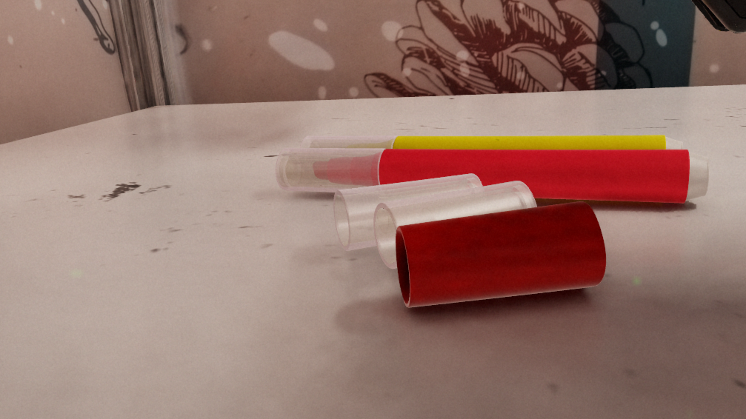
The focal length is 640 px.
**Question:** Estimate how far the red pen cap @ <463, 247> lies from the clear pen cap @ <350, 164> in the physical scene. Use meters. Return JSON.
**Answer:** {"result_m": 0.10}

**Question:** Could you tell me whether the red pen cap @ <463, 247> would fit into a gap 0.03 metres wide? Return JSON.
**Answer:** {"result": true}

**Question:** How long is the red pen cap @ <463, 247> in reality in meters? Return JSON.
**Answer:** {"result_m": 0.04}

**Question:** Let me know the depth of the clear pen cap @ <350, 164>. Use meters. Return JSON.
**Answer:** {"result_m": 0.21}

